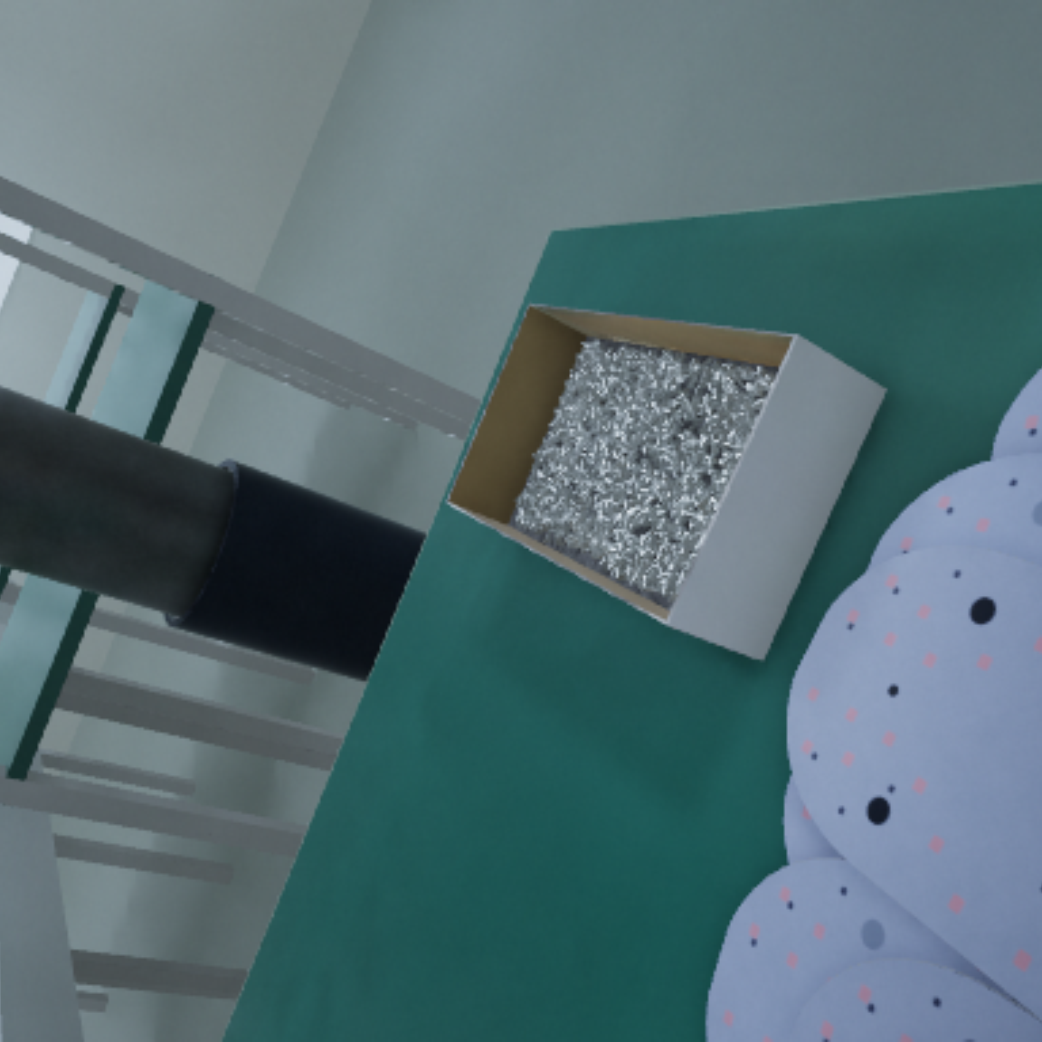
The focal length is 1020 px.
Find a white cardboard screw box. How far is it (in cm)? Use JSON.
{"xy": [720, 601], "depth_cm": 32.2}
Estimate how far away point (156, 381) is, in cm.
147.4
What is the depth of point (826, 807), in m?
0.29
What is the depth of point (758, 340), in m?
0.34
